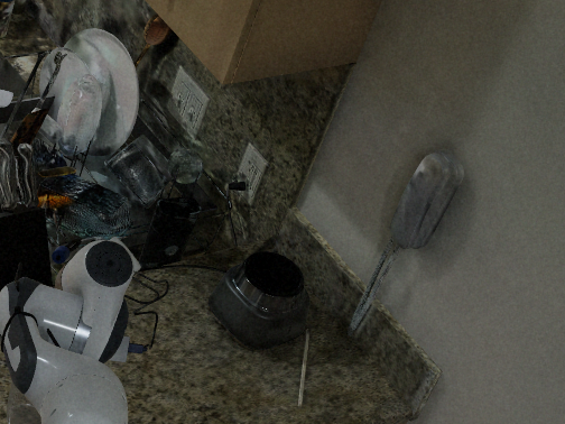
How far away does the clear container near (139, 173) sit from the point where this was shot, in meters? Round it. Around 3.3 m.
Tell me the distance between the camera and the spot at (215, 362). I need it in meters. Round it. Around 3.0 m.
What's the depth to the spot at (330, 265), in meters? Round it. Around 3.1 m.
What's the distance to the spot at (192, 11) from the camera position, in meters? Round it. Around 2.8 m.
